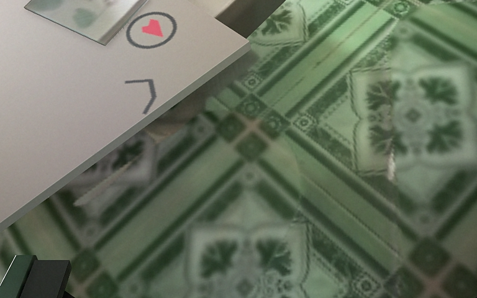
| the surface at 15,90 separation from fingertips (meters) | 0.41 |
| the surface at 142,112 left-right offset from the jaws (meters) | 0.09 left |
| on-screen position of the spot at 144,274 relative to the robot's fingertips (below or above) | below |
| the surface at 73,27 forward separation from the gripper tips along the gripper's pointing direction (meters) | 0.37 |
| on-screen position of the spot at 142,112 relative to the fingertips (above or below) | above |
